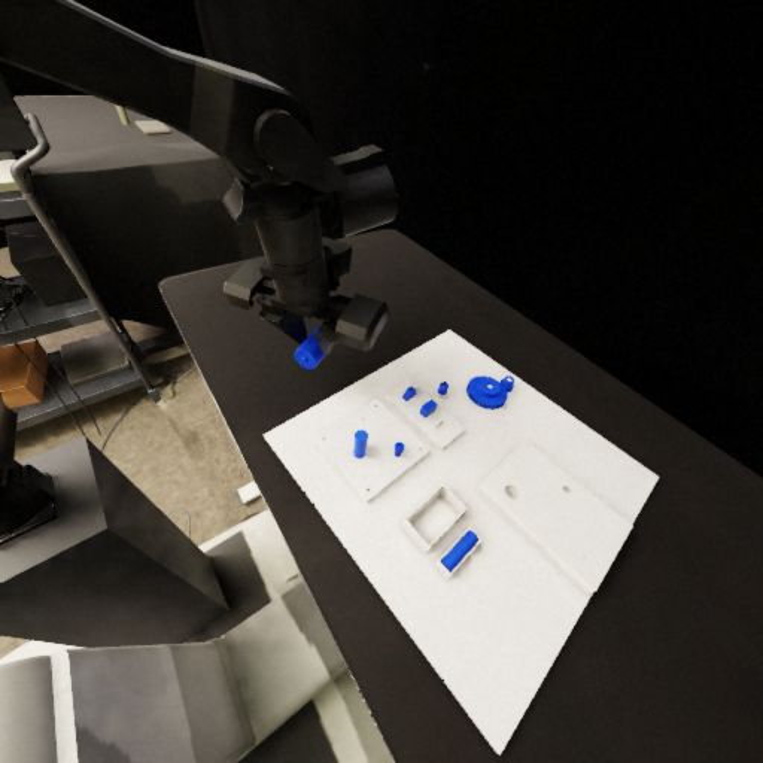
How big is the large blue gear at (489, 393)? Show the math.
Real span ≈ 6.2 cm
Opposite edges: (468, 383), (505, 401)
Span in the image = √((505 − 468)² + (401 − 383)²) = 41 px
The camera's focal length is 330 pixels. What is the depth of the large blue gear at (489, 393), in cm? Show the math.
Depth = focal length × real span / span in the image = 330 × 6.2 / 41 = 49.9 cm
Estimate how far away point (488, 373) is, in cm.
56.4
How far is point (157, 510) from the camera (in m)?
0.59
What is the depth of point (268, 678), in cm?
62.4
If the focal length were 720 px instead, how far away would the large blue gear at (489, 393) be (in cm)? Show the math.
Depth = focal length × real span / span in the image = 720 × 6.2 / 41 = 108.9 cm
